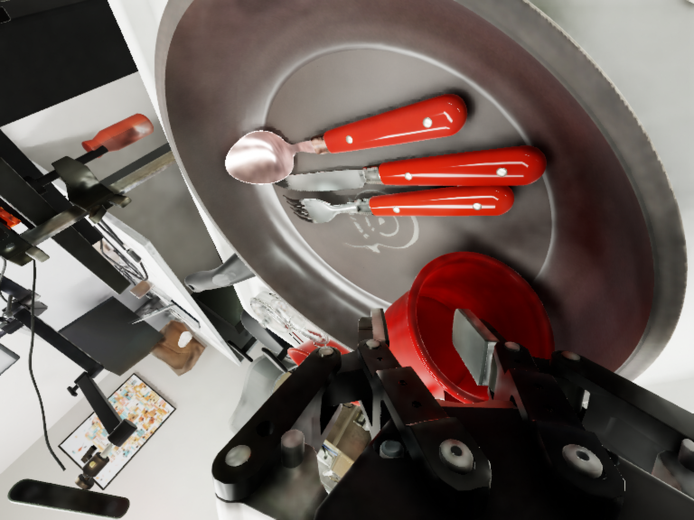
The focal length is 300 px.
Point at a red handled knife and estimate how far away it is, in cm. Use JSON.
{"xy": [505, 162], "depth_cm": 13.7}
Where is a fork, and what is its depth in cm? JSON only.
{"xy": [466, 202], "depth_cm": 16.2}
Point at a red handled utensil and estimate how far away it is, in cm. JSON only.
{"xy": [251, 164], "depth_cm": 24.7}
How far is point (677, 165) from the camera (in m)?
0.117
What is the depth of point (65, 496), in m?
0.492
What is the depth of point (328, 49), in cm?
15.7
